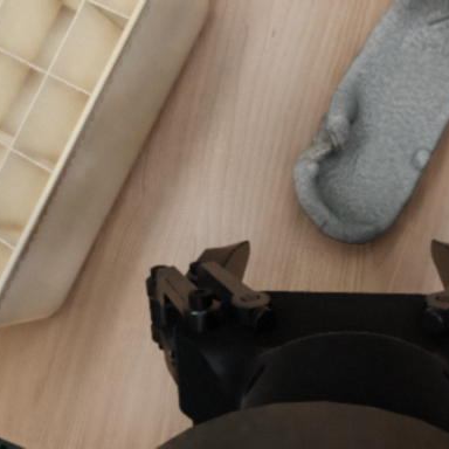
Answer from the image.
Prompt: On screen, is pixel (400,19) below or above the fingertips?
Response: Above

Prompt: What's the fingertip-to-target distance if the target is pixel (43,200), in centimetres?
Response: 17.6 cm

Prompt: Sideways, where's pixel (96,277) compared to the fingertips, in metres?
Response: Left: 0.176 m

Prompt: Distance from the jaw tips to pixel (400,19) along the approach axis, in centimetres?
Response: 10.5 cm

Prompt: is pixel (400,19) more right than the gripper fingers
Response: Yes

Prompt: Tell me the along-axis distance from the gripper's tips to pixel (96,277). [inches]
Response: 3.7 in

